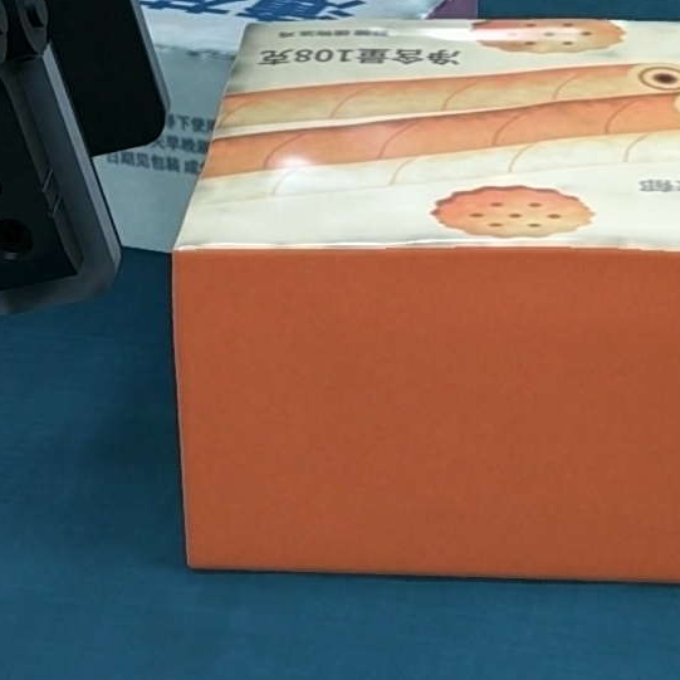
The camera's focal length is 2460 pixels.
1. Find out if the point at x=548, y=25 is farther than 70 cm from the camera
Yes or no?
No.
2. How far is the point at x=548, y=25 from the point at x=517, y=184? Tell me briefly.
That's roughly 6.3 cm.
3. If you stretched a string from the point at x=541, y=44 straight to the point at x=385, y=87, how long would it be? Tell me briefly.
Around 3.1 cm.
